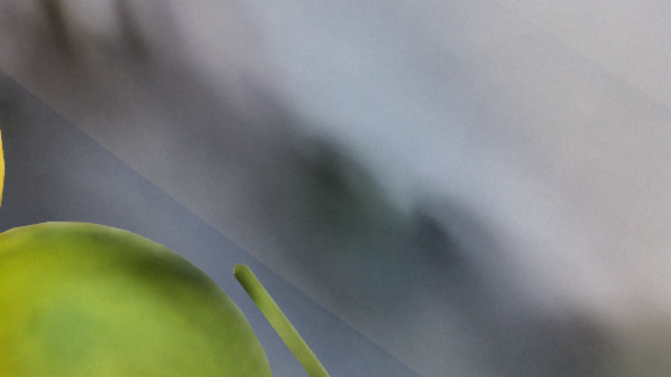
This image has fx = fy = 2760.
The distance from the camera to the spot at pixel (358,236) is 0.371 metres.
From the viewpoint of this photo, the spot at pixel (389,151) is 0.355 metres away.
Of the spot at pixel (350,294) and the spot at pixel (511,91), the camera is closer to the spot at pixel (511,91).
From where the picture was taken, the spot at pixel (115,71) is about 0.387 metres away.
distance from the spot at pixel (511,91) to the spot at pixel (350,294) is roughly 0.060 metres
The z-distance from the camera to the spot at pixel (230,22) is 0.360 metres.
